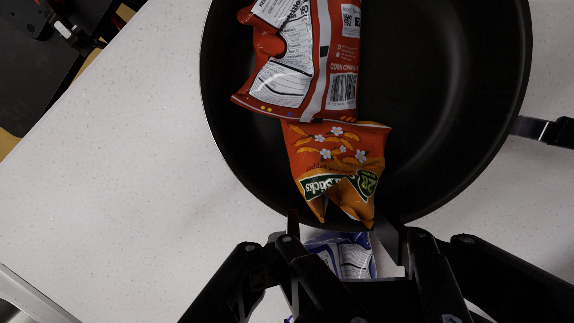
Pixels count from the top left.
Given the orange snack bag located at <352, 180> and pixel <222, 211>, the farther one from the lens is pixel <222, 211>.
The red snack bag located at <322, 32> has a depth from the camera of 18.1 cm.
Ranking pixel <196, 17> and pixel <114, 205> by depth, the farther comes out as pixel <114, 205>.
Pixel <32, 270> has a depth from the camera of 29.7 cm.
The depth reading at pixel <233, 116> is 24.0 cm.
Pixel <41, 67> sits 32.2 cm from the camera.
